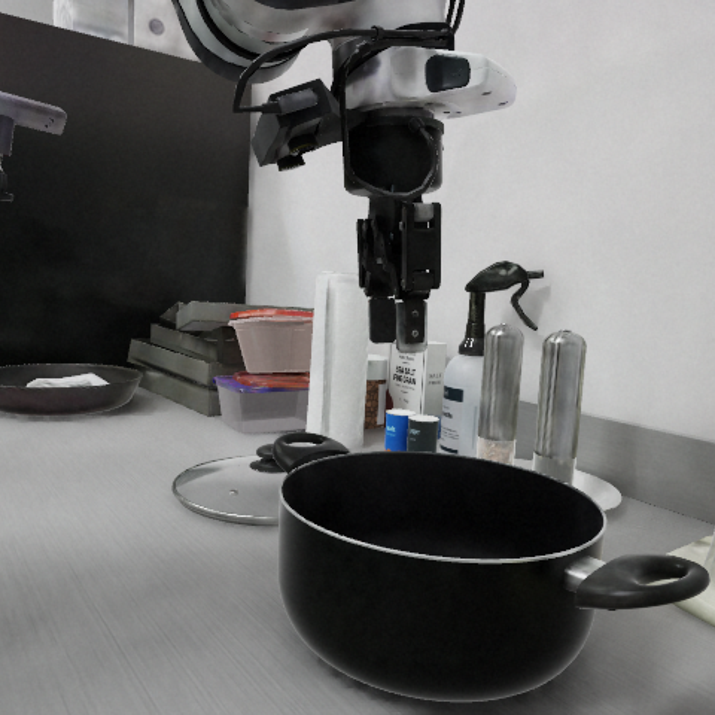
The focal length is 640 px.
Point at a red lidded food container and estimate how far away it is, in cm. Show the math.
Position in the image: (289, 335)
Edges: (271, 317), (271, 372)
Apparent size = 372 - 317 = 55 px
Real size ≈ 9.4 cm
Distance = focal length × real size / apparent size = 640 × 9.4 / 55 = 109.4 cm
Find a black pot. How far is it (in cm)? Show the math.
Position in the image: (477, 569)
Edges: (278, 552), (646, 607)
Apparent size = √((646 - 278)² + (607 - 552)²) = 372 px
Real size ≈ 23.0 cm
Distance = focal length × real size / apparent size = 640 × 23.0 / 372 = 39.6 cm
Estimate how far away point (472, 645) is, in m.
0.382
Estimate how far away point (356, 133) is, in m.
0.458
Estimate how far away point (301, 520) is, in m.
0.427
